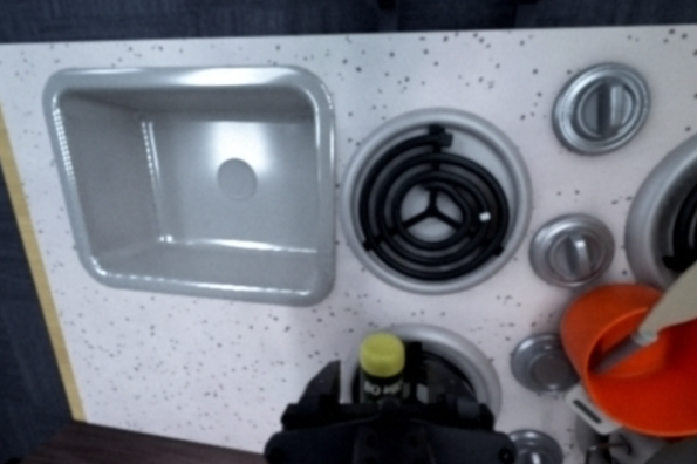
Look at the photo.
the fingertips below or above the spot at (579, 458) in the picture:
Above
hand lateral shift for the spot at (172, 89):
Left: 160 millimetres
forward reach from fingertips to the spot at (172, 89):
11 millimetres
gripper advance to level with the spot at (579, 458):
72 millimetres
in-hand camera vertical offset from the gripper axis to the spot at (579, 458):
Down: 95 millimetres
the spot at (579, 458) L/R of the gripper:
Right
